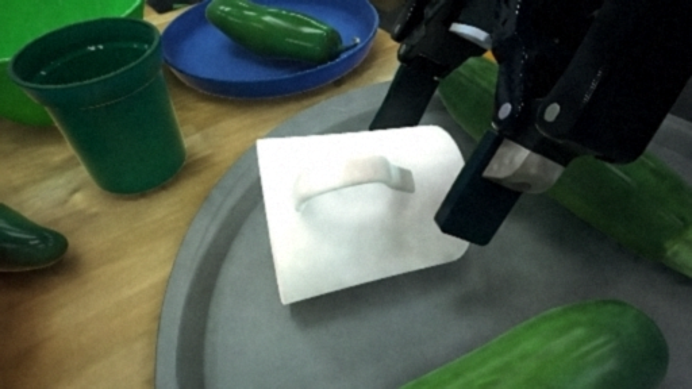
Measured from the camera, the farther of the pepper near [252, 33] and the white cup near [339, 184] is the pepper.
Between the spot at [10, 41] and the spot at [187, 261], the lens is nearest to the spot at [187, 261].
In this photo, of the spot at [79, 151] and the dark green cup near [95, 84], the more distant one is the spot at [79, 151].
